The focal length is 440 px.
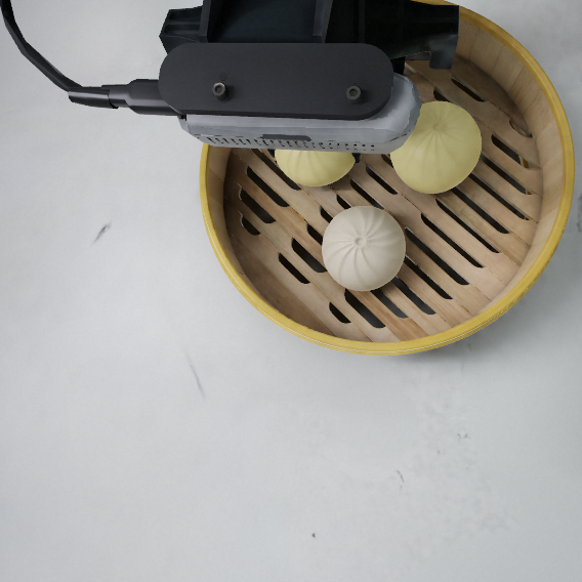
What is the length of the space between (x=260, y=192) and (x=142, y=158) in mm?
117

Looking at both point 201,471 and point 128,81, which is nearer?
point 201,471

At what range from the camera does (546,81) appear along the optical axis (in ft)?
0.782

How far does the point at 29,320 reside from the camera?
1.171 ft

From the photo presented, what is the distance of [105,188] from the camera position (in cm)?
35.7

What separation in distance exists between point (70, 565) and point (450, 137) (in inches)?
15.57

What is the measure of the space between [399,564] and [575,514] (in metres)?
0.116

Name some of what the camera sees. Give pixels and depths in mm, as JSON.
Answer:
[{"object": "yellow bun", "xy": [437, 156], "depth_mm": 250}, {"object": "white bun", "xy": [350, 260], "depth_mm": 252}, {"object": "steamer basket", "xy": [513, 271], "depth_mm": 270}]

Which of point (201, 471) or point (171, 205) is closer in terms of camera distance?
point (201, 471)

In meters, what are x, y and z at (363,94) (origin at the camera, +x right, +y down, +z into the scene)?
(0.023, -0.063, 0.138)

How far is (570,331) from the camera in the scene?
28.7cm

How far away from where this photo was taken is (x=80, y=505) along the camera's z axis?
33.4 cm

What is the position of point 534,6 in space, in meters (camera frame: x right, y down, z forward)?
(0.178, -0.208, 0.310)

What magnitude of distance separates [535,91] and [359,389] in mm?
217

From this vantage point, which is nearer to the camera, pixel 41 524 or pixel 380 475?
pixel 380 475

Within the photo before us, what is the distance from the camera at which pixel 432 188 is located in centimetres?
26.3

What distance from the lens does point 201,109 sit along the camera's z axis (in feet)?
0.487

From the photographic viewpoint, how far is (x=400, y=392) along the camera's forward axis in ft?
0.990
